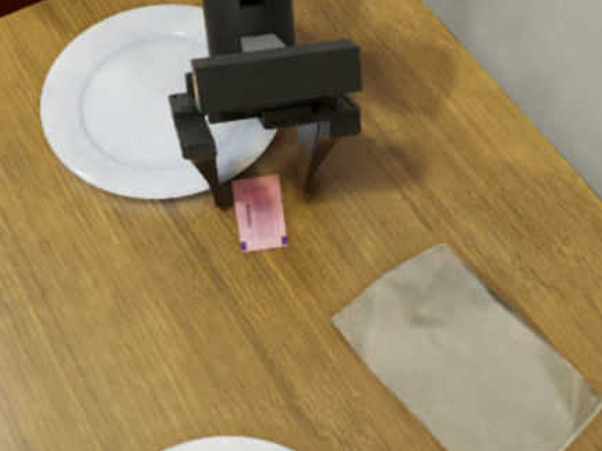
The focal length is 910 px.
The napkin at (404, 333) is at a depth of twenty-four inches.
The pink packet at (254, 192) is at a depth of twenty-six inches.
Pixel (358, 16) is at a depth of thirty inches.
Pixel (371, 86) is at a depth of twenty-eight inches.
